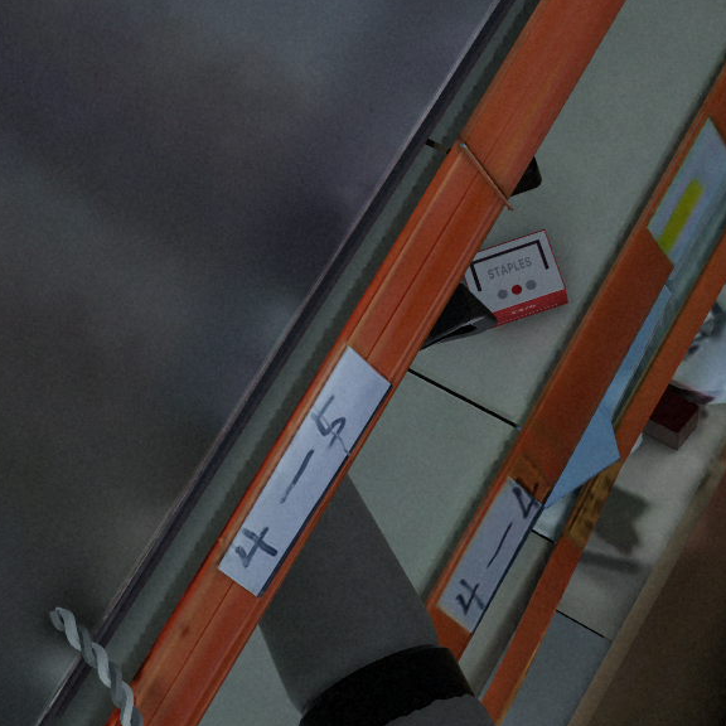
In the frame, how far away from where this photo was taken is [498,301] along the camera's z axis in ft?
2.67

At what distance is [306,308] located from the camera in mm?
452

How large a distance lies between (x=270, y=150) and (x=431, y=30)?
65mm

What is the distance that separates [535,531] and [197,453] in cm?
78.6

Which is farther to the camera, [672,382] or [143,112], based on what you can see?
[672,382]

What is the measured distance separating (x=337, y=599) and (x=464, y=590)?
286 mm

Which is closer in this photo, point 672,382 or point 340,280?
point 340,280

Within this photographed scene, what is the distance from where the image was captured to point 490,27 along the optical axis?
1.540 ft

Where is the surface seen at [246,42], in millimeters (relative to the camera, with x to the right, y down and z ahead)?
(-39, -107, 472)

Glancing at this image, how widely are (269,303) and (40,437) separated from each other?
0.08 metres

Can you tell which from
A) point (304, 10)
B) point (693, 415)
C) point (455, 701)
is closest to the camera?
point (304, 10)

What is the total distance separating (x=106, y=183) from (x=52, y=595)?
5.34 inches

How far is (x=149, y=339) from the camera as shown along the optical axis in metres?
0.45

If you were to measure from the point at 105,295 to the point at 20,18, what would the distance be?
0.11 metres

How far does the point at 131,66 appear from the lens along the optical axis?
478 millimetres

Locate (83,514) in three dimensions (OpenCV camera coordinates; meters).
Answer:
(-0.085, 0.046, 0.433)

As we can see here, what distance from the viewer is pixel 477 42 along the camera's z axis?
1.538 feet

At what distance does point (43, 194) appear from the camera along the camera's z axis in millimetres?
470

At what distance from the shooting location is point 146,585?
1.441ft

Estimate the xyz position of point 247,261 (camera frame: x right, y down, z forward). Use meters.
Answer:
(-0.036, -0.032, 0.448)

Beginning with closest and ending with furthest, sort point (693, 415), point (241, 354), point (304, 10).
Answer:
1. point (241, 354)
2. point (304, 10)
3. point (693, 415)

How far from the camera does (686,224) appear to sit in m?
0.84

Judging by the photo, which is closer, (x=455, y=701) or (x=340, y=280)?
(x=340, y=280)
